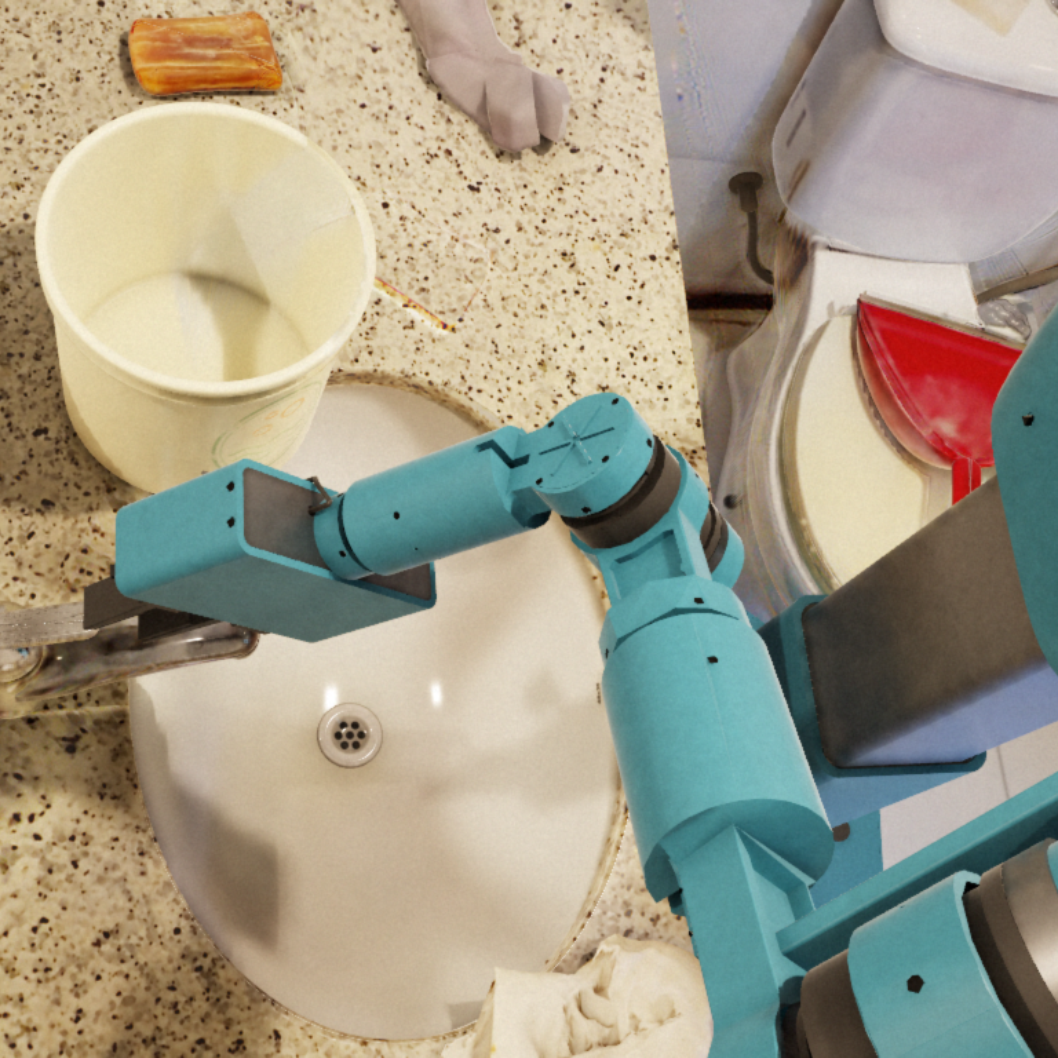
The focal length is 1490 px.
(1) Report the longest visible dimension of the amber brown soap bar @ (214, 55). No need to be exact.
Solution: Approximately 0.11 meters.
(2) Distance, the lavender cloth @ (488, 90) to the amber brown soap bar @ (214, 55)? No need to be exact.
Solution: roughly 0.21 meters
